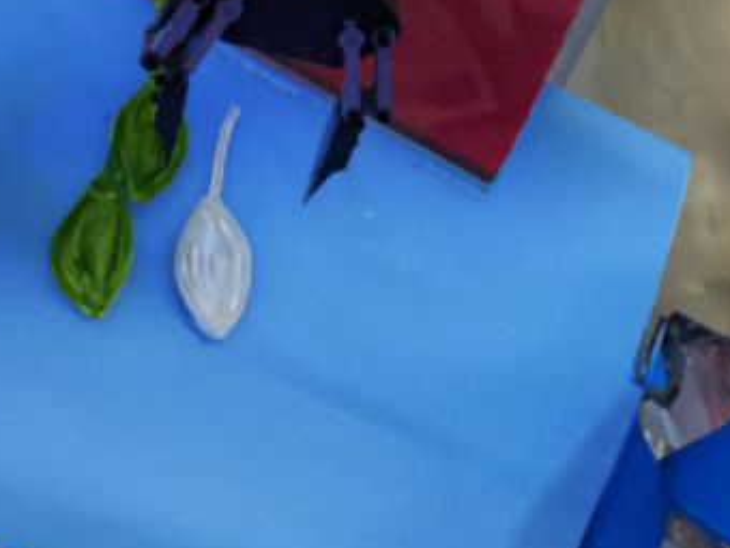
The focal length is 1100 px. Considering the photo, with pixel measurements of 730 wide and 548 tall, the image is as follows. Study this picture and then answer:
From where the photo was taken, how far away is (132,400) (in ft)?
1.78

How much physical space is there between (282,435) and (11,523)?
0.454 ft

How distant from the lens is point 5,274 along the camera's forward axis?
1.800 ft

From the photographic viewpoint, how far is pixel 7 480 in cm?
51.0

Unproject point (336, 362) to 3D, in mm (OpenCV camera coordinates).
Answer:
(-15, 47, 583)

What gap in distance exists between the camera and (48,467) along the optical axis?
0.52 meters

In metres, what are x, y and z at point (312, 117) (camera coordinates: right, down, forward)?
(-0.030, -0.091, 0.637)

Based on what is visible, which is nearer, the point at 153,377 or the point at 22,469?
the point at 22,469

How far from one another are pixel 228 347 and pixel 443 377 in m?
0.12

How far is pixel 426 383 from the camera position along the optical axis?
59.3 centimetres

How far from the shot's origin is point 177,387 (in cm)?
55.2

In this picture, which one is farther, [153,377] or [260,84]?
[260,84]

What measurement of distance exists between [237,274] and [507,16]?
0.25 metres

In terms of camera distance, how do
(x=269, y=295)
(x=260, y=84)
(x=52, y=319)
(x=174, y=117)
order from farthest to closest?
(x=260, y=84)
(x=269, y=295)
(x=52, y=319)
(x=174, y=117)

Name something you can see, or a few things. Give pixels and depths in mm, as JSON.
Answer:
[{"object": "white petal", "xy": [224, 254], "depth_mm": 580}]

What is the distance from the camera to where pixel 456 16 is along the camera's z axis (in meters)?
0.69

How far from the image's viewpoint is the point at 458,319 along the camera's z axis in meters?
0.61

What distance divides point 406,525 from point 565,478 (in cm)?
9.5
